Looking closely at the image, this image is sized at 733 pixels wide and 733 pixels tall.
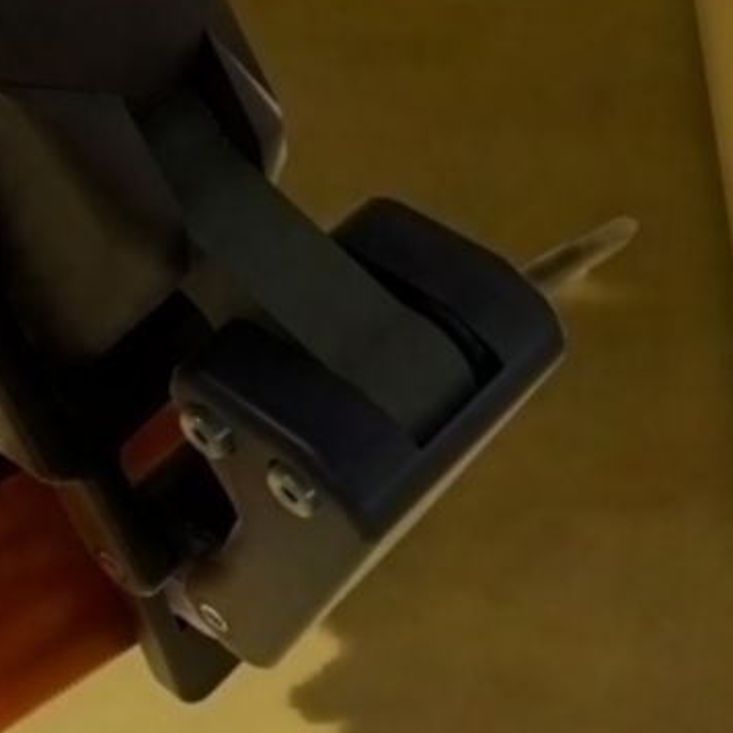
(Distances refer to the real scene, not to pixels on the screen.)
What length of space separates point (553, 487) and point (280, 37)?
0.184 meters

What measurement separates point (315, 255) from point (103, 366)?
43 mm

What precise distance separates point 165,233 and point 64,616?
89mm

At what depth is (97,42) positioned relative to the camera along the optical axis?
4.95 inches

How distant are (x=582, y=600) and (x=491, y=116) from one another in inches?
6.65

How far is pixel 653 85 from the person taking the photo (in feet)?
1.538

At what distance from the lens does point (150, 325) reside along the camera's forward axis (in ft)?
0.584

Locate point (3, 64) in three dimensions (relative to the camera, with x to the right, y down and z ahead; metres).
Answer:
(-0.027, -0.023, 0.122)

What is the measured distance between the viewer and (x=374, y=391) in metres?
0.135

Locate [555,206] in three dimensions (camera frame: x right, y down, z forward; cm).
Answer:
(4.8, -4.1, 42.4)

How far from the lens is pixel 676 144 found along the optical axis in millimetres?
448

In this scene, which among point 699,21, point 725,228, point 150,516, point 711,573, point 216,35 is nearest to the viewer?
point 216,35

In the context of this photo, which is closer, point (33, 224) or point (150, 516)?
point (33, 224)

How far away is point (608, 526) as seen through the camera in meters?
0.343

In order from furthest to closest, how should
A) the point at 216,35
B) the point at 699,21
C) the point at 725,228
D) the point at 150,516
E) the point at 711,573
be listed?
the point at 699,21 > the point at 725,228 > the point at 711,573 > the point at 150,516 > the point at 216,35

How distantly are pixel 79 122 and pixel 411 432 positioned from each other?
0.121 ft

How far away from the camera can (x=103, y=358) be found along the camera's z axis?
0.176 m

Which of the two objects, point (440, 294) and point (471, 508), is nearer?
point (440, 294)

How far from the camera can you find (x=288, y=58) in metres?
0.466

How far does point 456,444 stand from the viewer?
0.451 feet

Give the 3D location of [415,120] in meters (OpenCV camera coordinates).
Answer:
(0.013, -0.066, 0.448)

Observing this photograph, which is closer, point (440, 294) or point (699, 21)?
point (440, 294)

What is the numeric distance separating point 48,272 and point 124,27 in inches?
1.19
